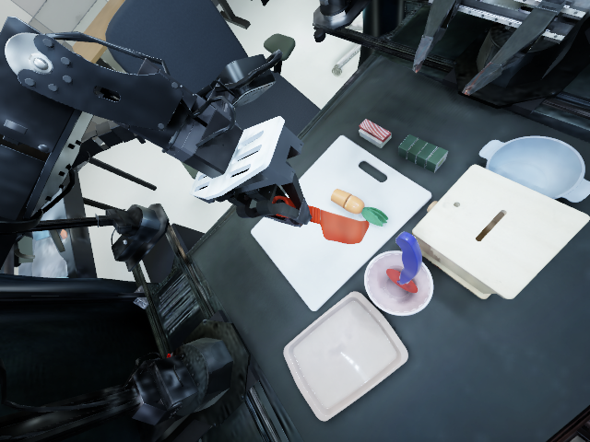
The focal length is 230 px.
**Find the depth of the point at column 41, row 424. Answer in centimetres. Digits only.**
26.3

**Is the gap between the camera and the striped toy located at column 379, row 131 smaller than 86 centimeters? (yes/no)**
yes

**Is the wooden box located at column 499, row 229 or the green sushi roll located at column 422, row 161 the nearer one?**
wooden box

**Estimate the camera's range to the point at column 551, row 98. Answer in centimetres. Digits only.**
42.3

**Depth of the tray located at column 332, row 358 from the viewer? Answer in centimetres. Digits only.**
45.9

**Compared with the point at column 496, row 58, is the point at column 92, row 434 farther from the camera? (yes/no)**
yes

